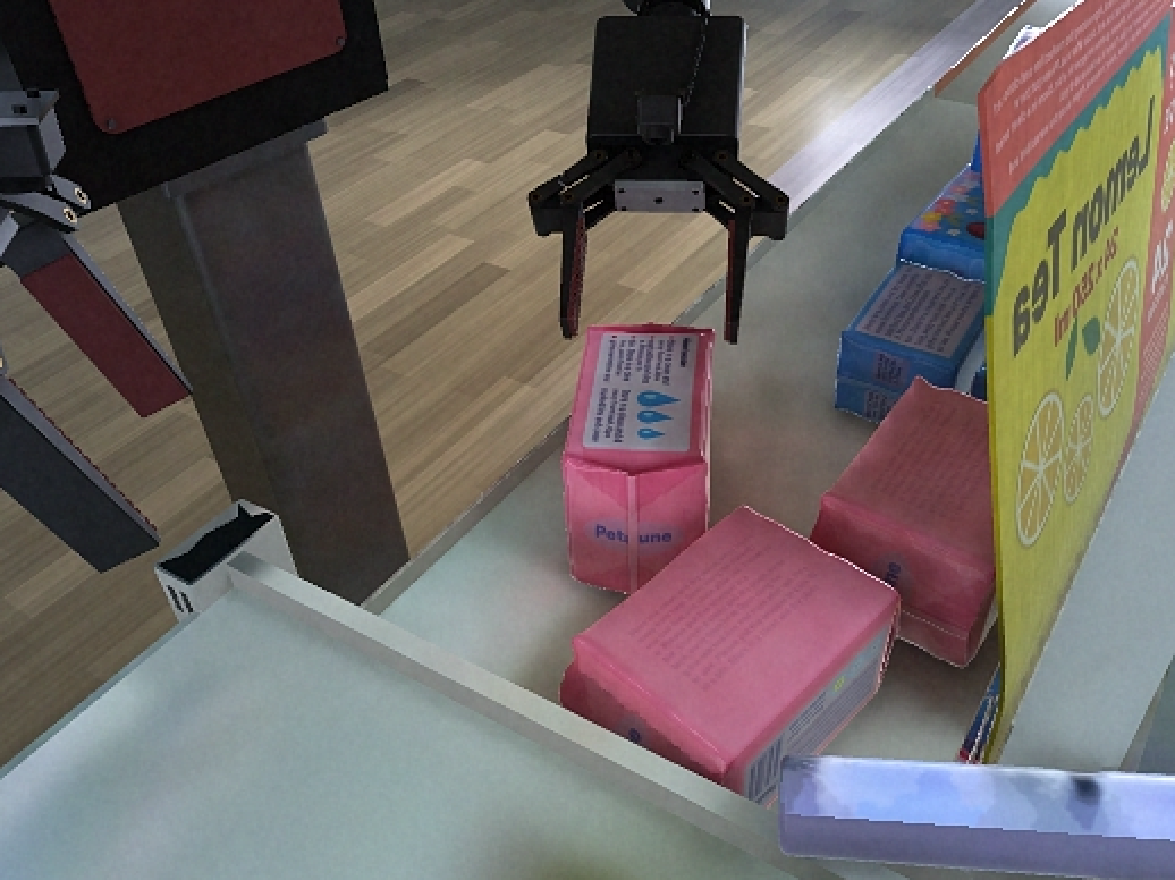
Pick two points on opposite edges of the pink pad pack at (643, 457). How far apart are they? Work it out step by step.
Physical size ~ 7.7 cm
Edges: (563, 455), (709, 460)
Size in pixels = sqrt((709 - 563)**2 + (460 - 455)**2) = 146 px
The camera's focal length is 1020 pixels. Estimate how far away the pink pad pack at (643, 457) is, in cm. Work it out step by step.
Distance from the camera = focal length * physical size / size in pixels = 1020 * 7.7 / 146 = 53.8 cm
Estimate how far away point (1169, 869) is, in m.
0.350
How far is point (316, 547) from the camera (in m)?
1.140
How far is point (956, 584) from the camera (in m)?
0.508
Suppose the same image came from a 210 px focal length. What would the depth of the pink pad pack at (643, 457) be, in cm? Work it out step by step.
Distance from the camera = focal length * physical size / size in pixels = 210 * 7.7 / 146 = 11.1 cm
